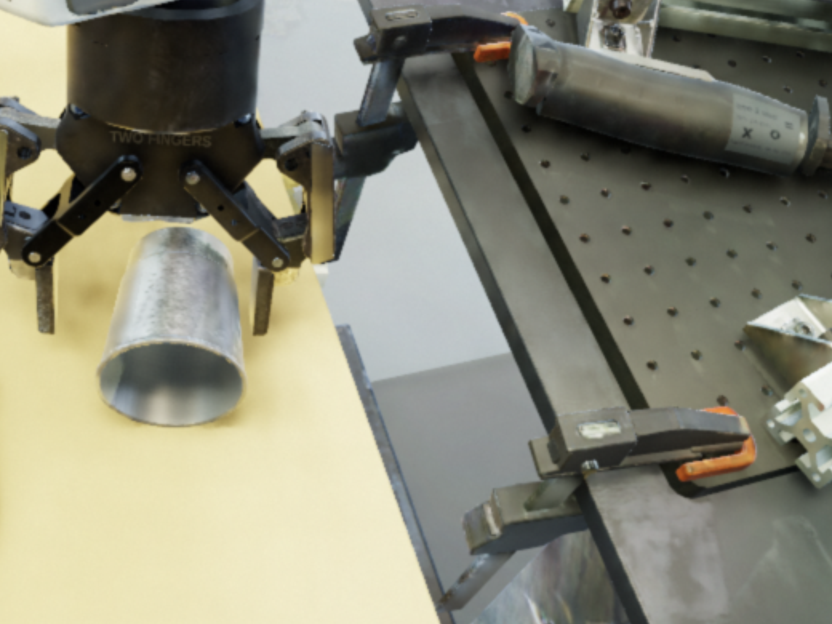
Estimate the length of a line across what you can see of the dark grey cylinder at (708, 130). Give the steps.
True size: about 4.4 cm
Endpoints: (702, 158), (721, 81)
Apparent size = sqrt((721 - 702)^2 + (158 - 81)^2) = 79 px
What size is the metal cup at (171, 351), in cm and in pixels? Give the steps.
True size: about 8.9 cm
Endpoints: (171, 227), (171, 427)
Apparent size = 427 - 227 = 200 px
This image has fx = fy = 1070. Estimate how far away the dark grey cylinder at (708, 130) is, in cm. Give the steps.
Depth = focal length * true size / apparent size = 1070 * 4.4 / 79 = 59.6 cm
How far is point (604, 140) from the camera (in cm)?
60.8
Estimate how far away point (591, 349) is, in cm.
53.9
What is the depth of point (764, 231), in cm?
58.4
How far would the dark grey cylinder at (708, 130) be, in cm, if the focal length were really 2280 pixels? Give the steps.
Depth = focal length * true size / apparent size = 2280 * 4.4 / 79 = 127.0 cm
